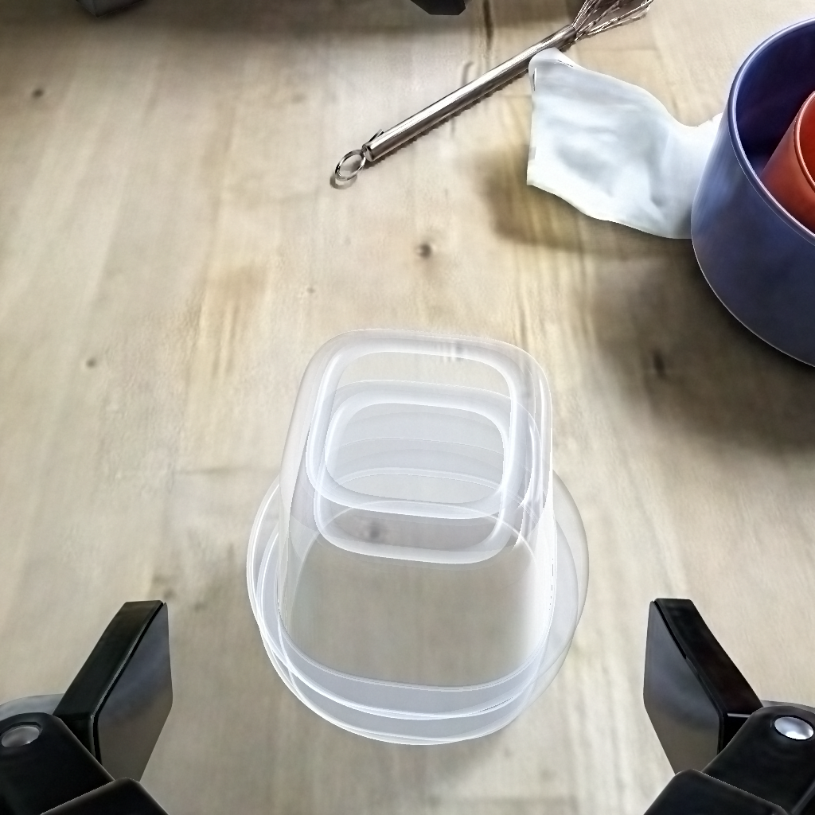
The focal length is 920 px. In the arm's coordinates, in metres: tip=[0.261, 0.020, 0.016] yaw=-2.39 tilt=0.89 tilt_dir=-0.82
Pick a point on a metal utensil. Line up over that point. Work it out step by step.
Metal utensil: at (497, 75)
Going straight down, the gripper lands at: (407, 701)
Error right in the image ~ 0.035 m
Error up in the image ~ 0.240 m
Image right, in the arm's axes = (cos(yaw), sin(yaw)) = (cos(-2.39), sin(-2.39)) = (-0.731, -0.683)
Image up, in the arm's axes = (-sin(yaw), cos(yaw)) = (0.683, -0.731)
Move = error right * image right + error up * image up = 0.035 * (-0.731, -0.683) + 0.240 * (0.683, -0.731) = (0.138, -0.199) m
Target = tip + move = (0.261, 0.020) + (0.138, -0.199) = (0.399, -0.179) m
Distance to move = sqrt(0.138**2 + (-0.199)**2) = 0.242 m
Lined up before moving (within 0.02 m)? 0.242 >= 0.02, so no
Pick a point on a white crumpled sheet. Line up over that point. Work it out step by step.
White crumpled sheet: at (611, 169)
Going straight down, the gripper lands at: (407, 701)
Error right in the image ~ 0.068 m
Error up in the image ~ 0.171 m
Image right, in the arm's axes = (cos(yaw), sin(yaw)) = (cos(-2.39), sin(-2.39)) = (-0.731, -0.683)
Image up, in the arm's axes = (-sin(yaw), cos(yaw)) = (0.683, -0.731)
Move = error right * image right + error up * image up = 0.068 * (-0.731, -0.683) + 0.171 * (0.683, -0.731) = (0.067, -0.171) m
Target = tip + move = (0.261, 0.020) + (0.067, -0.171) = (0.328, -0.151) m
Distance to move = sqrt(0.067**2 + (-0.171)**2) = 0.184 m
Lined up before moving (within 0.02 m)? 0.184 >= 0.02, so no
